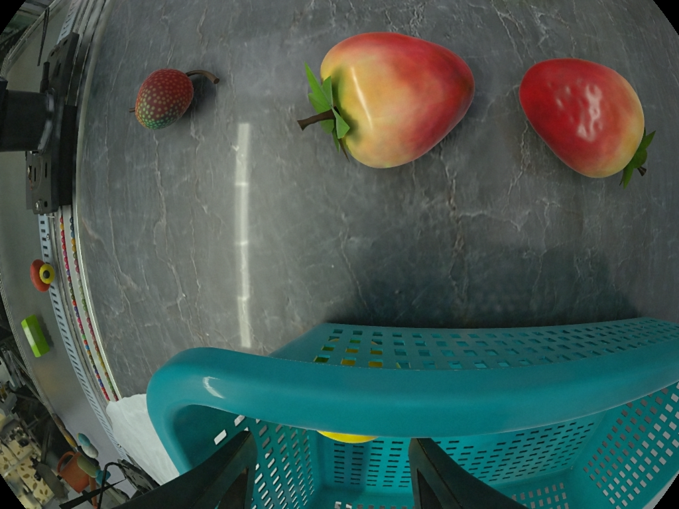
> Tell me how far it is between the red speckled fruit seen at (163,85) and the teal plastic basket seen at (506,403). Tell me briefly.
~20.2 cm
> Distance of the teal plastic basket seen at (506,403) from the lens? Tell me briefly.
Around 4.8 cm.
> How far from the camera would you say the spot at (280,462) is? Tell me briefly.
That's 13.6 cm.
> How much distance lies between the spot at (280,462) and the spot at (163,117), point to point? Tell me briefly.
Just about 21.8 cm.
> Depth estimate for the red speckled fruit seen at (163,85), please. Tell me briefly.
Approximately 11.7 cm.
> Give me the depth of the spot at (380,138). Tell me briefly.
Roughly 9.4 cm from the viewpoint.
> If I'm looking through this camera, how far away is the spot at (338,42)? Tell me briefly.
The camera is 13.0 cm from the spot at (338,42).
> camera to the spot at (163,117) distance pls
Tell me briefly.
Estimated at 12.6 cm.
